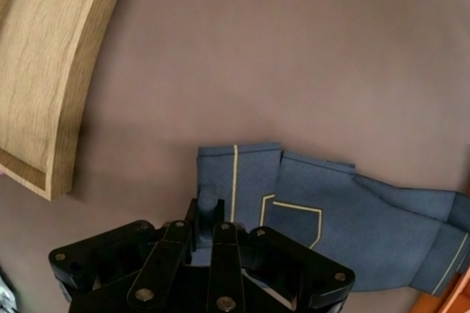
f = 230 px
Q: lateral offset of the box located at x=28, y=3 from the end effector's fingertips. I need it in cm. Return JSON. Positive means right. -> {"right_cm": -25.1}
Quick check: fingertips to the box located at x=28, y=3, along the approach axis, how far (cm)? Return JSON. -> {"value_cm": 5.8}
